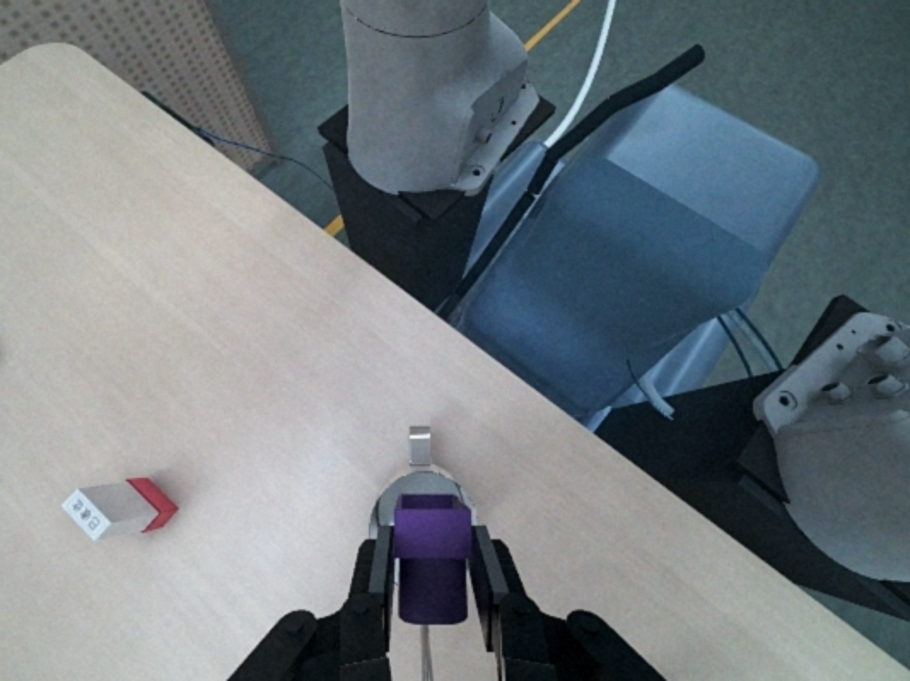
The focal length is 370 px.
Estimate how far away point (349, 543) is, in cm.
28.2
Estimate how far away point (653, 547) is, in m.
0.283
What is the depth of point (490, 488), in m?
0.295
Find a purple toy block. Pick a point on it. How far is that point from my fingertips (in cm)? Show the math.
Where the fingertips would meet: at (432, 555), depth ≈ 14.9 cm
Purple toy block: at (431, 555), depth ≈ 14.5 cm
Forward = object depth - fingertip depth = 14.5 - 14.9 = -0.4 cm
Right of the fingertips ≈ -0.1 cm
Down from the fingertips ≈ -0.2 cm
Straight-line distance = √(forward² + right² + down²) = √((-0.4)² + (-0.1)² + (-0.2)²) = 0.5 cm
